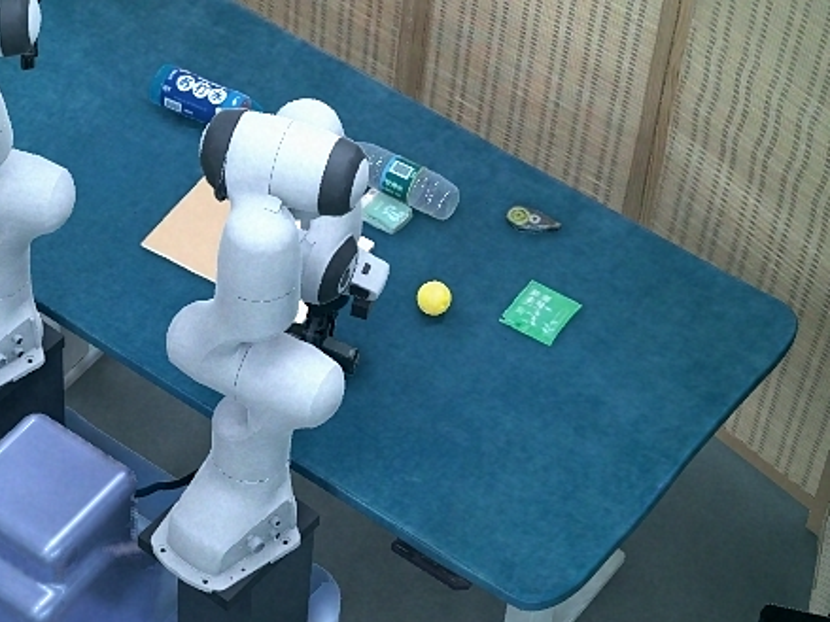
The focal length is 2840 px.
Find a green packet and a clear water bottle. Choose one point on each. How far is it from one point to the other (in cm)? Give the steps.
Green packet: at (536, 311), depth ≈ 434.7 cm
Clear water bottle: at (388, 174), depth ≈ 445.7 cm
Offset in the image plane ≈ 30.7 cm
Depth offset = 445.7 − 434.7 = 11.0 cm
Straight-line distance = √(offset in the image plane² + depth offset²) = √(30.7² + 11.0²) = 32.6 cm
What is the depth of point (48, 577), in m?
4.05
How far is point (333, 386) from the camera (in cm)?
376.1
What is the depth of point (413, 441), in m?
4.19
